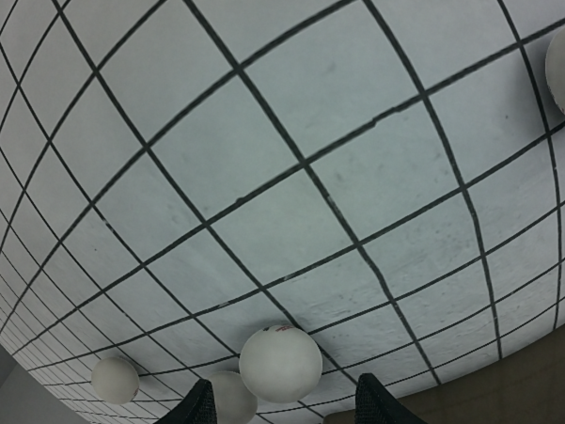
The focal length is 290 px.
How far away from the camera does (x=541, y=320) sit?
124 mm

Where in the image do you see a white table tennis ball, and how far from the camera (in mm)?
(110, 373), 159 mm

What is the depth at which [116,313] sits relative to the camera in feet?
0.51

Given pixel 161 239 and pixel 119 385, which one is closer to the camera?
pixel 161 239

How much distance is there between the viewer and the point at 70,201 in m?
0.12

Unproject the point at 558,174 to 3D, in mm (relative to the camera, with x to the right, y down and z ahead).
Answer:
(122, -16, 85)

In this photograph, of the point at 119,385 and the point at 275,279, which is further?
the point at 119,385

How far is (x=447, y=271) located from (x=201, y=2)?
0.476ft

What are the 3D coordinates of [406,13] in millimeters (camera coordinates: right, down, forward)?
(40, -64, 71)

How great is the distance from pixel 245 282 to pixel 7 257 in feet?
0.69

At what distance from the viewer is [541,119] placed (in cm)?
7.7

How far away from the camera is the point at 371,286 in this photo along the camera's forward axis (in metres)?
0.12

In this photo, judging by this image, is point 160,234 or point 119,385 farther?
point 119,385

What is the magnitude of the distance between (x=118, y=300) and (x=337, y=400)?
0.526 ft

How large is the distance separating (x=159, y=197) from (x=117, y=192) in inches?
0.87

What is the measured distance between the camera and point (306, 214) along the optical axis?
0.11 m

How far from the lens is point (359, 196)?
10.3 centimetres

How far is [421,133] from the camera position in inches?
3.49
